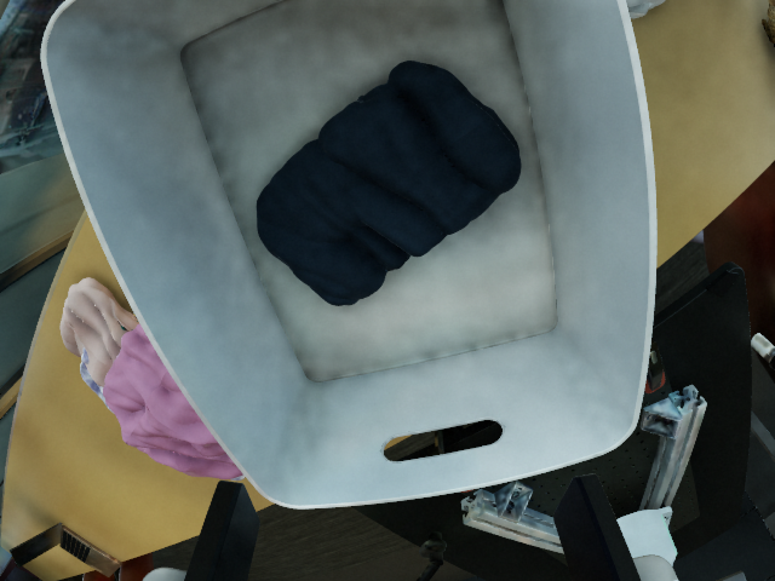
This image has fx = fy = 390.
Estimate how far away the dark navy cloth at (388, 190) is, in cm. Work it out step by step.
True size: about 12.1 cm
Edges: (331, 118), (434, 246)
Size in pixels = sqrt((434 - 331)^2 + (246 - 118)^2) = 164 px
Depth = focal length * true size / size in pixels = 390 * 12.1 / 164 = 28.8 cm
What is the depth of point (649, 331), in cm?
19.5
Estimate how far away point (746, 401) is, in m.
0.42
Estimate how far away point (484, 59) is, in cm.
26.8
